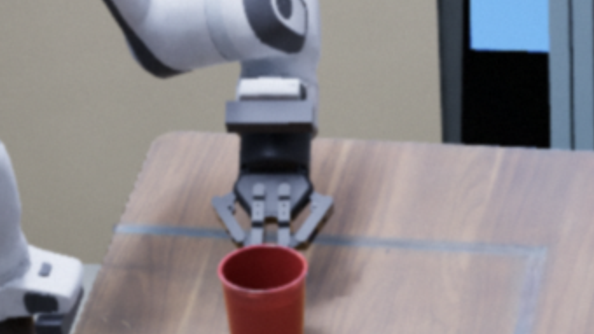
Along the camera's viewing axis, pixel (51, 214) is 5.74 metres out.
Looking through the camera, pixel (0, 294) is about 3.49 metres away.
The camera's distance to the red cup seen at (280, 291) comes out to 3.86 metres.
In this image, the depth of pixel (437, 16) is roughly 5.47 metres.
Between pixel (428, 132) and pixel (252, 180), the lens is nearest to pixel (252, 180).
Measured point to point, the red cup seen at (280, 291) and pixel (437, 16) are 1.66 metres apart.
